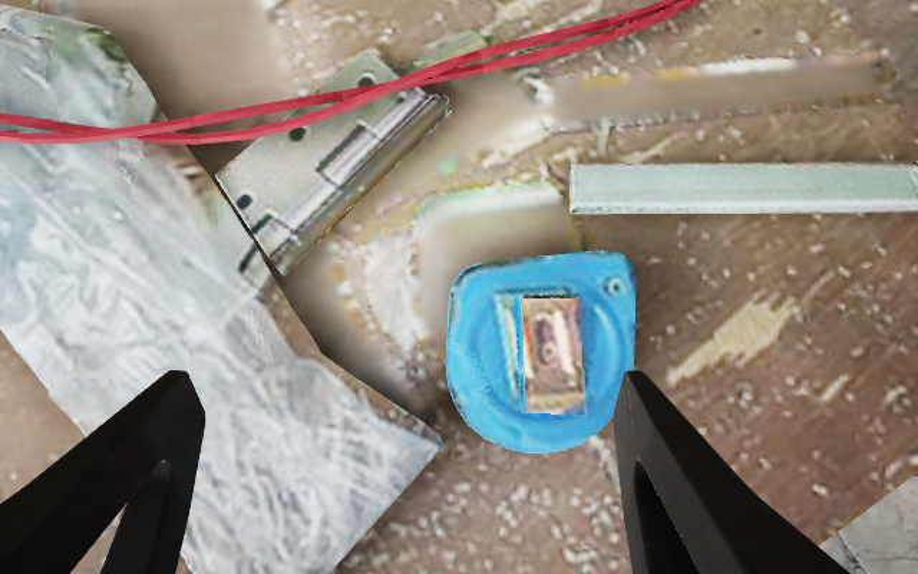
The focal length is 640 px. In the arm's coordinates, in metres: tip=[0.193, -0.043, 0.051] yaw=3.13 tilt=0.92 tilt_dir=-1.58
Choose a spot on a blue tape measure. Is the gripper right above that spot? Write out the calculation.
Blue tape measure: at (542, 337)
Going straight down, the gripper lands at: (429, 398)
Offset right in the picture: about 0.032 m
Offset up in the picture: about 0.015 m
Picture right, in the arm's axes = (cos(yaw), sin(yaw)) = (cos(3.13), sin(3.13)) = (-1.000, 0.012)
Picture up, in the arm's axes = (-sin(yaw), cos(yaw)) = (-0.012, -1.000)
Move = offset right * picture right + offset up * picture up = 0.032 * (-1.000, 0.012) + 0.015 * (-0.012, -1.000) = (-0.032, -0.015) m
Goal = tip + move = (0.193, -0.043) + (-0.032, -0.015) = (0.161, -0.058) m
Length of the move = sqrt((-0.032)^2 + (-0.015)^2) = 0.035 m
Lined up (within 0.02 m)? 0.035 >= 0.02, so no
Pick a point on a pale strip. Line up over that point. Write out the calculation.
Pale strip: at (887, 195)
Going straight down, the gripper lands at: (429, 398)
Offset right in the picture: about 0.143 m
Offset up in the picture: about 0.063 m
Picture right, in the arm's axes = (cos(yaw), sin(yaw)) = (cos(3.13), sin(3.13)) = (-1.000, 0.012)
Picture up, in the arm's axes = (-sin(yaw), cos(yaw)) = (-0.012, -1.000)
Move = offset right * picture right + offset up * picture up = 0.143 * (-1.000, 0.012) + 0.063 * (-0.012, -1.000) = (-0.144, -0.061) m
Goal = tip + move = (0.193, -0.043) + (-0.144, -0.061) = (0.049, -0.104) m
Length of the move = sqrt((-0.144)^2 + (-0.061)^2) = 0.156 m
Already lined up (within 0.02 m)? 0.156 >= 0.02, so no
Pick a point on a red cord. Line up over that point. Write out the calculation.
Red cord: at (661, 12)
Going straight down, the gripper lands at: (429, 398)
Offset right in the picture: about 0.076 m
Offset up in the picture: about 0.125 m
Picture right, in the arm's axes = (cos(yaw), sin(yaw)) = (cos(3.13), sin(3.13)) = (-1.000, 0.012)
Picture up, in the arm's axes = (-sin(yaw), cos(yaw)) = (-0.012, -1.000)
Move = offset right * picture right + offset up * picture up = 0.076 * (-1.000, 0.012) + 0.125 * (-0.012, -1.000) = (-0.077, -0.124) m
Goal = tip + move = (0.193, -0.043) + (-0.077, -0.124) = (0.116, -0.167) m
Length of the move = sqrt((-0.077)^2 + (-0.124)^2) = 0.146 m
Already lined up (within 0.02 m)? 0.146 >= 0.02, so no
